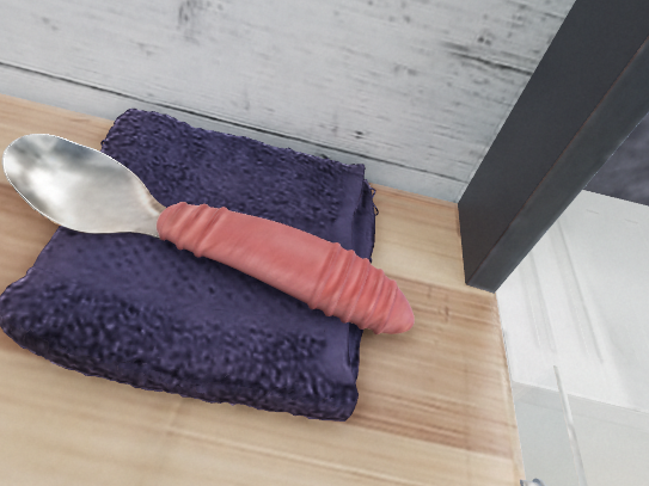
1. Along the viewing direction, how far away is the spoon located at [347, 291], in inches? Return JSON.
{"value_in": 5.2}
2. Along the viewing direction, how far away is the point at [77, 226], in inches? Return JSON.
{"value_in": 5.5}
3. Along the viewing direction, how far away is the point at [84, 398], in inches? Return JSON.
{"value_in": 4.7}
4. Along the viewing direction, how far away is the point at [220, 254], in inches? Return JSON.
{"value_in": 5.3}
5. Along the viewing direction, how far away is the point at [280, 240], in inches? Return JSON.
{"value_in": 5.4}
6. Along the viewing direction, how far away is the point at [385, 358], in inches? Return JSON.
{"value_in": 5.8}
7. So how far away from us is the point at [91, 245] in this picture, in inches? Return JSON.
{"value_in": 5.5}
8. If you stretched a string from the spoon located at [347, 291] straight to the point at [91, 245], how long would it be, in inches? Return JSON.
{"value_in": 3.2}
